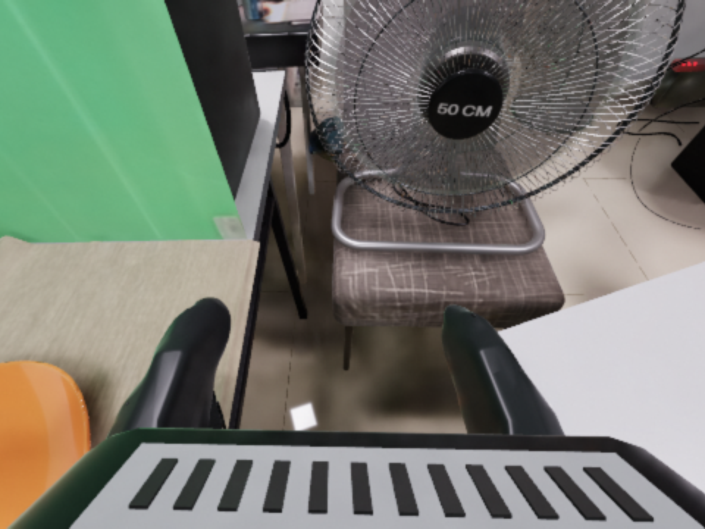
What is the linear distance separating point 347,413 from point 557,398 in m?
0.78

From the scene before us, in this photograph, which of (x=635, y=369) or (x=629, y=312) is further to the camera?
(x=629, y=312)

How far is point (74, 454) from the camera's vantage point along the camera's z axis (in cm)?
21.4

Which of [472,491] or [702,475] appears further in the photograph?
[702,475]

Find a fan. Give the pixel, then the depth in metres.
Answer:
[466,72], 0.481 metres

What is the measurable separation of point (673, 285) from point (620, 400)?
132 mm

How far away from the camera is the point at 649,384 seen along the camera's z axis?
0.27 m

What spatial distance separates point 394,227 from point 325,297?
488 millimetres

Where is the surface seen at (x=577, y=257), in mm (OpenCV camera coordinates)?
(800, -23, 1310)

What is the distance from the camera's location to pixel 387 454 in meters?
0.02

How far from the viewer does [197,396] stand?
0.10 meters

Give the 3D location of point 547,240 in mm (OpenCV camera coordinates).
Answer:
(721, -90, 1360)

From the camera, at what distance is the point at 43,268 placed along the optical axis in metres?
0.33

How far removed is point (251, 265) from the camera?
0.33 meters

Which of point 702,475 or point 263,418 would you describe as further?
point 263,418

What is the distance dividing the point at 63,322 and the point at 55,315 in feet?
0.05

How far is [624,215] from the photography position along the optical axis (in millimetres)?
1444

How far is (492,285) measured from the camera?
2.262 ft
